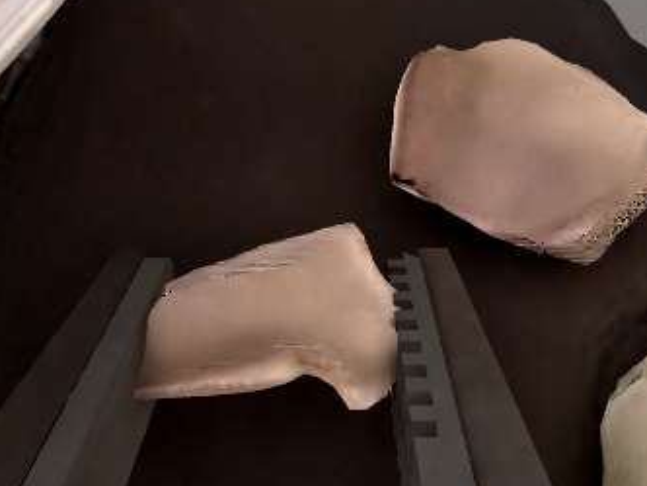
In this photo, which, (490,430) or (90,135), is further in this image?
(90,135)

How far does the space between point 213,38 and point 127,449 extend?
80 millimetres

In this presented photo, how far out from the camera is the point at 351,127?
0.402 ft

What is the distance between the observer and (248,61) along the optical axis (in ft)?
0.423

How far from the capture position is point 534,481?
55mm

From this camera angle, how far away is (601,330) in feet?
0.349

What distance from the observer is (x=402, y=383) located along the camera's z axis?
7.0 centimetres

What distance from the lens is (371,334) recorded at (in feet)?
0.247

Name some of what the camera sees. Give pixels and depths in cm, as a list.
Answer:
- dumpling [322,276]: 7.9 cm

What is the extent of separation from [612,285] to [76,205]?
8.0 cm

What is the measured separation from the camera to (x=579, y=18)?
0.434ft

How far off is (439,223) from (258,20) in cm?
5.0

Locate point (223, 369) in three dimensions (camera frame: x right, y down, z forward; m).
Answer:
(-0.009, 0.012, 0.072)

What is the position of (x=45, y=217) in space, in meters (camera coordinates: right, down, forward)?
(-0.042, -0.004, 0.116)

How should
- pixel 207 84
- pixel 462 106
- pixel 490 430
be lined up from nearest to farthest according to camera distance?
pixel 490 430 < pixel 462 106 < pixel 207 84

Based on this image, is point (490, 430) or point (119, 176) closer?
point (490, 430)

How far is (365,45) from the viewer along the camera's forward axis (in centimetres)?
13.0

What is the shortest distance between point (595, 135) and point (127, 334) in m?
0.063
